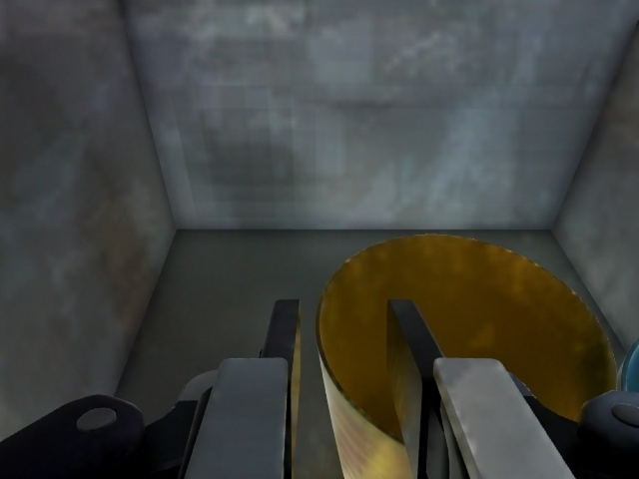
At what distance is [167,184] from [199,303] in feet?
0.250

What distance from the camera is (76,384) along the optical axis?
0.172 m

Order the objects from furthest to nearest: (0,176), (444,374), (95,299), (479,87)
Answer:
(479,87)
(95,299)
(0,176)
(444,374)

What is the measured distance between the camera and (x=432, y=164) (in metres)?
0.263

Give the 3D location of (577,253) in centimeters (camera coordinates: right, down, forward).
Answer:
(14.7, 0.8, 26.4)

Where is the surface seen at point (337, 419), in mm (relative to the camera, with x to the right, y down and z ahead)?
(5, 49, 126)

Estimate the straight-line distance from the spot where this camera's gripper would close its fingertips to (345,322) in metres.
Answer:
0.041

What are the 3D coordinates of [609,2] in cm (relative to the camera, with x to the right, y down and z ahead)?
(13.1, -10.7, 21.0)

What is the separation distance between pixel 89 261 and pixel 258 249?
11.0 cm

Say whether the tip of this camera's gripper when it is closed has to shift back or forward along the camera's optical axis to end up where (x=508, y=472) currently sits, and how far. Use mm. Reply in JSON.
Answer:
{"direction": "back", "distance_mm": 70}

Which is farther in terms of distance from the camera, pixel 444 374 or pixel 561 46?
pixel 561 46

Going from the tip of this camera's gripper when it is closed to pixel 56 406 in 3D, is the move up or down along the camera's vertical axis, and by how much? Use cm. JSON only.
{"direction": "down", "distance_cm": 3.3}

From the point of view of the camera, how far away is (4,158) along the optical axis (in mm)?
132

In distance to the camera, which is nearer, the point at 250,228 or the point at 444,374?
the point at 444,374

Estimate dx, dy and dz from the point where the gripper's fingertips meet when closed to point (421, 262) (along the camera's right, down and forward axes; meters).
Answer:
(0.030, -0.016, 0.045)

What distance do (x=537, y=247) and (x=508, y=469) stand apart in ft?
0.855

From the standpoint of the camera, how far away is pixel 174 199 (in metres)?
0.278

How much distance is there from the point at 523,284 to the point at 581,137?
14.7 centimetres

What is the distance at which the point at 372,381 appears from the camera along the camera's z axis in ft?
0.614

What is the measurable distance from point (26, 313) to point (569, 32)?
251 mm

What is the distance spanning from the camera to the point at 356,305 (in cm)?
15.8

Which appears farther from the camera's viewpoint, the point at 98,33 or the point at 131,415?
the point at 98,33

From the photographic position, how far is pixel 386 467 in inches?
4.49

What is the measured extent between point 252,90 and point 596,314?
211mm

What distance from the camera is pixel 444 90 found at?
0.235 metres

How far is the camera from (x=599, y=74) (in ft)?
0.756

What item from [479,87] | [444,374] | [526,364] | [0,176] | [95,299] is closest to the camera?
[444,374]
